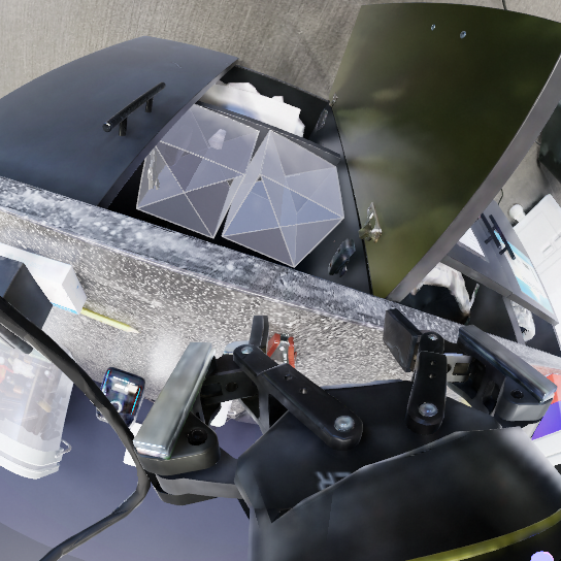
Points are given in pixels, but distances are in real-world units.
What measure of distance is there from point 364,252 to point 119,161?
0.306 m

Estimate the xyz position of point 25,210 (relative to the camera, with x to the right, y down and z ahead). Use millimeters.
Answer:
(-205, -53, 160)

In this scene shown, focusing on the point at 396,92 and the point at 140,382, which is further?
the point at 140,382

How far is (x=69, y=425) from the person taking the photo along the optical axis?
516 mm

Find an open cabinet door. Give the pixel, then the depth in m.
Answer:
[467,90], 0.167 m

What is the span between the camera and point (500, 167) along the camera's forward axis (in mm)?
145

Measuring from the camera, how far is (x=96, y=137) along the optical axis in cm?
25.2

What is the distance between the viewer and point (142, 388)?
1.476 feet

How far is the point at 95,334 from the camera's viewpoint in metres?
0.326

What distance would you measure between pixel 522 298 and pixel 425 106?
541 millimetres

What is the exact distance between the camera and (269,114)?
2.271 ft

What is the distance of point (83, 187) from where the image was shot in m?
0.212

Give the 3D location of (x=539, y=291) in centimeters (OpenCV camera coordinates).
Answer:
(78.6, 4.6, 61.7)

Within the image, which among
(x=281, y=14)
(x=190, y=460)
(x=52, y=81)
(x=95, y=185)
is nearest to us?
(x=190, y=460)

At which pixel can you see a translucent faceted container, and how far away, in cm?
(289, 198), 49.6 cm

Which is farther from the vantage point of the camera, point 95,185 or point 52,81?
point 52,81

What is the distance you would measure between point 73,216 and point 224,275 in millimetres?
132

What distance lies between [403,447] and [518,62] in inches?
9.41

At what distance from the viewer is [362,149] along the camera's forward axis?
40.5 centimetres
